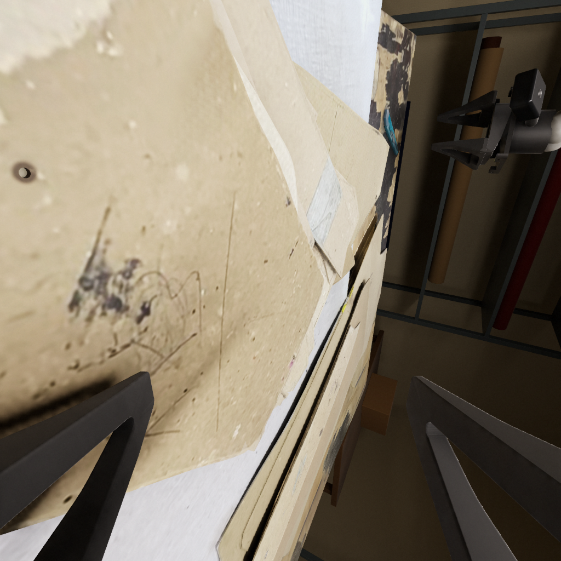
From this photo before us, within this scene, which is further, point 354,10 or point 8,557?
point 354,10

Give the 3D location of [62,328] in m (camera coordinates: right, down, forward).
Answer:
(-0.062, 0.014, 0.092)

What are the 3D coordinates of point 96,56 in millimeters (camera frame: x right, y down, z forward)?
(-46, -56, 81)

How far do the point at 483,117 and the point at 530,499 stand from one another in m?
0.58

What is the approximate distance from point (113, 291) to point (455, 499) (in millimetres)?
115

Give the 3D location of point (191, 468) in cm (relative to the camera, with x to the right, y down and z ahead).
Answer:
(-4.7, 10.0, 17.2)

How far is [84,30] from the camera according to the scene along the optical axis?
0.08 meters

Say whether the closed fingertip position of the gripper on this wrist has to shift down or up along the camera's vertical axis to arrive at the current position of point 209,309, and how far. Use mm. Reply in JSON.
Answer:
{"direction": "up", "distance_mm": 24}

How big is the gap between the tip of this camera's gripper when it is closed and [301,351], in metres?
0.21

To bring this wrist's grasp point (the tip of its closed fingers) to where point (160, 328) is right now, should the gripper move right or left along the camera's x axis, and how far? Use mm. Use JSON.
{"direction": "left", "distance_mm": 46}

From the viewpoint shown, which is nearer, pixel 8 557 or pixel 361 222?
pixel 8 557

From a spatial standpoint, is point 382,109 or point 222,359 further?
point 382,109

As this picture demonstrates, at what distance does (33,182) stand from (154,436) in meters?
0.11

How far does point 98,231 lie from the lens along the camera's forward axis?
9.3 centimetres

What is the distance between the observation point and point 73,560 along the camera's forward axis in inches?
3.01

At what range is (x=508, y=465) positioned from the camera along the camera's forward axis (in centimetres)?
6.4

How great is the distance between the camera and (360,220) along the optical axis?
42.0cm

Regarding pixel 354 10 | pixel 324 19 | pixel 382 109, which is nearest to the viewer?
pixel 324 19

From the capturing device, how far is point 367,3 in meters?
0.29

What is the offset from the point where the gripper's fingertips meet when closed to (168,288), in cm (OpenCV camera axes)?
(-4.3, -3.4, 1.1)

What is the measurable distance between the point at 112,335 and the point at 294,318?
0.489 ft

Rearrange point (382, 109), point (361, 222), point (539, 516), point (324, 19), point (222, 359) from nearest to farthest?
point (539, 516), point (222, 359), point (324, 19), point (361, 222), point (382, 109)

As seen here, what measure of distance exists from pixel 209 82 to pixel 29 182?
69 mm

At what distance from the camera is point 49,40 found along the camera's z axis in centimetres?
7.2

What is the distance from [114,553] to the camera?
0.17m

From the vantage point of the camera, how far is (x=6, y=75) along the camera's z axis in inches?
2.65

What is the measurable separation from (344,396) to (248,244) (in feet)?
1.71
